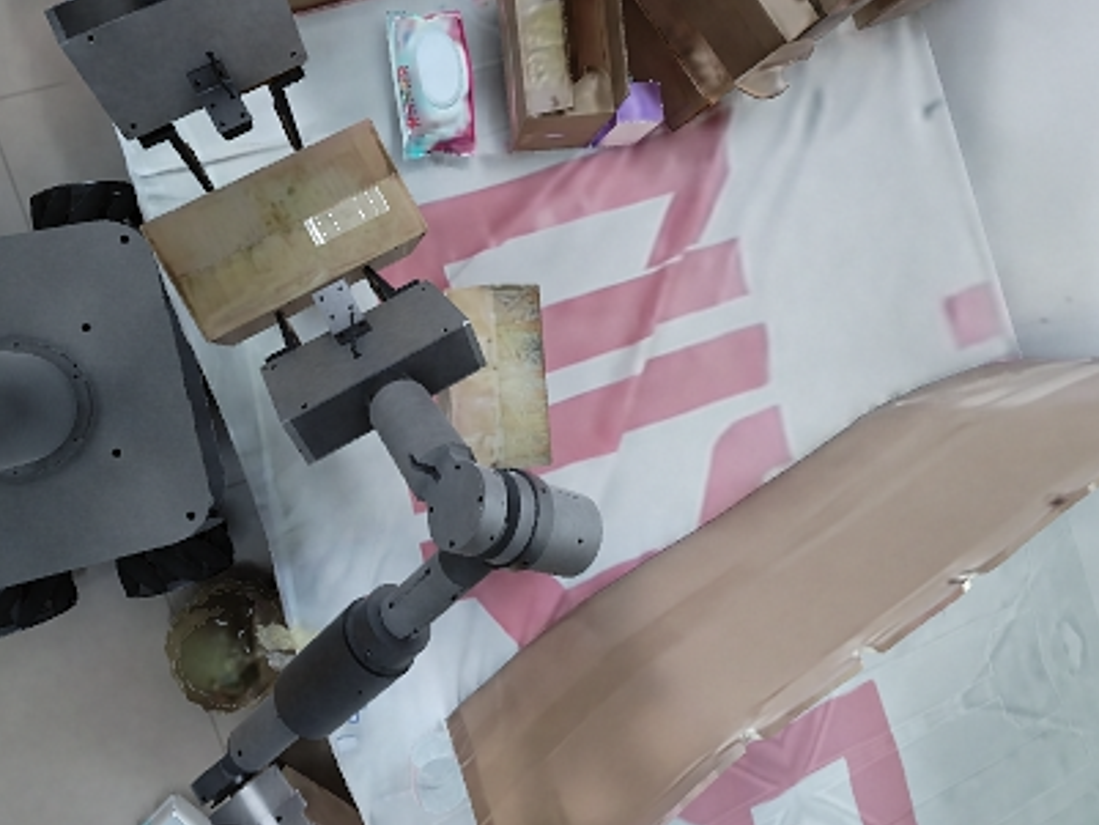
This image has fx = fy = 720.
Query: For the brown cardboard sheet @ (x=648, y=741) and the small brown carton @ (x=563, y=83), which is farther from the camera?
Result: the small brown carton
Query: Work out which of the brown carton @ (x=242, y=272) and the wet wipes pack @ (x=426, y=89) is closer to the camera.
Result: the brown carton
Query: How long is the wet wipes pack @ (x=426, y=89) at its longest point? Roughly is fine. Don't use digits.
Result: sixteen centimetres
Query: How wide should I open the fingers to get around the wet wipes pack @ (x=426, y=89)? Roughly is fine. Don't use digits.
Result: ten centimetres
Query: Give me the direct distance from the brown cardboard sheet @ (x=648, y=741) to the small brown carton @ (x=563, y=83). Roughly is fine. Don't use digits.
Result: sixty-nine centimetres
Query: Could you work out the distance between the brown carton @ (x=242, y=272) and the wet wipes pack @ (x=426, y=89)? Roughly is fine. Don't use digits.
Result: forty centimetres
